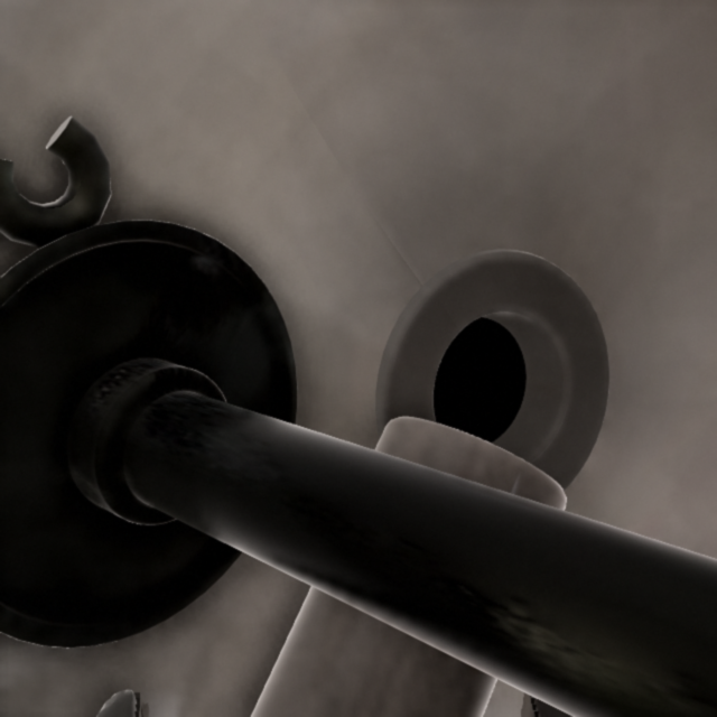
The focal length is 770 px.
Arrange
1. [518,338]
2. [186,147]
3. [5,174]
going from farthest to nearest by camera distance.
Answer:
[518,338] > [186,147] > [5,174]

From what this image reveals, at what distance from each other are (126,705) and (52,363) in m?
0.04

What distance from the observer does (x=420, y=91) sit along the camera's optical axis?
0.384 feet

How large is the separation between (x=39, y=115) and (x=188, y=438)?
0.04m

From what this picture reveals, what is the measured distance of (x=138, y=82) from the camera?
9.2 centimetres

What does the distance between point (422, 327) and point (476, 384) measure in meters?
0.04

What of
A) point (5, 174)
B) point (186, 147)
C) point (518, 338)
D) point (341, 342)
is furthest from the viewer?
point (518, 338)

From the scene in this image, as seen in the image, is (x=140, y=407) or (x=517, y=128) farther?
(x=517, y=128)

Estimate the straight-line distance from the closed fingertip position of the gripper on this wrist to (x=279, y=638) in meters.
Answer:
0.02

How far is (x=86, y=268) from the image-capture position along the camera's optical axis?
0.272 feet

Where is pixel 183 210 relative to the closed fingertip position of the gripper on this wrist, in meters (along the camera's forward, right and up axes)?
(0.004, -0.020, 0.065)

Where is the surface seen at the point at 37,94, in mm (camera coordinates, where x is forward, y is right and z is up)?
(84, -35, 29)

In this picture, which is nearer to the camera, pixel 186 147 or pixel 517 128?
pixel 186 147

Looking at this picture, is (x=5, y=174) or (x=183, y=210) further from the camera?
(x=183, y=210)

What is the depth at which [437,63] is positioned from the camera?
4.61 inches

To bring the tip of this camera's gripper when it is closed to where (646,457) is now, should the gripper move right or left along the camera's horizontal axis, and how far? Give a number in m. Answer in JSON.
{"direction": "right", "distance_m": 0.059}

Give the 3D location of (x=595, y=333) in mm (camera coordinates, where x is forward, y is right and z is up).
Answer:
(141, 43, 5)

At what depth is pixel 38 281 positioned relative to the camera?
79mm

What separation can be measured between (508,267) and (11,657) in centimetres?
9.3

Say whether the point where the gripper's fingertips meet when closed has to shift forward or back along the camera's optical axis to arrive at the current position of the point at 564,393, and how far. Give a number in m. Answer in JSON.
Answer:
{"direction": "forward", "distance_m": 0.044}

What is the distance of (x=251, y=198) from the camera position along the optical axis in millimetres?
106

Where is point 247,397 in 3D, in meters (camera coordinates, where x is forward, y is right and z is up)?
(0.104, -0.015, -0.005)

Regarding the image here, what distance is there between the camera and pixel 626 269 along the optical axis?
144 millimetres

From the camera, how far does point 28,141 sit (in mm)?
85

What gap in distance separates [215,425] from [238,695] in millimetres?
58

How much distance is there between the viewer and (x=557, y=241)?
0.447ft

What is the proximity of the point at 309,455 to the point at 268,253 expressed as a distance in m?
0.05
